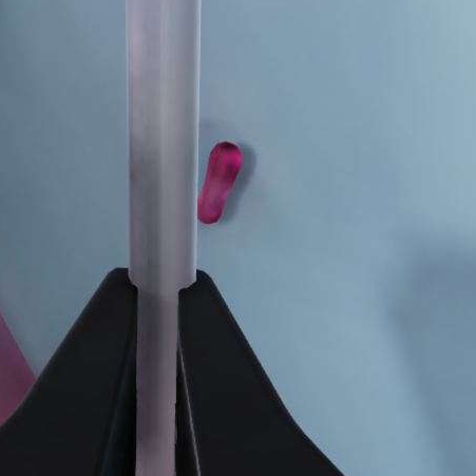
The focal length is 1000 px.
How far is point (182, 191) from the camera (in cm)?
9.7
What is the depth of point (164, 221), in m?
0.097
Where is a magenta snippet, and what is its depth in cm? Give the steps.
Location: (209, 202)
Opposite edges: (208, 223), (230, 142)
Size in pixels = sqrt((230 - 208)^2 + (223 - 142)^2) = 84 px
True size: about 1.4 cm
Distance = focal length * true size / size in pixels = 1000 * 1.4 / 84 = 16.7 cm
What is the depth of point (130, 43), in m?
0.093
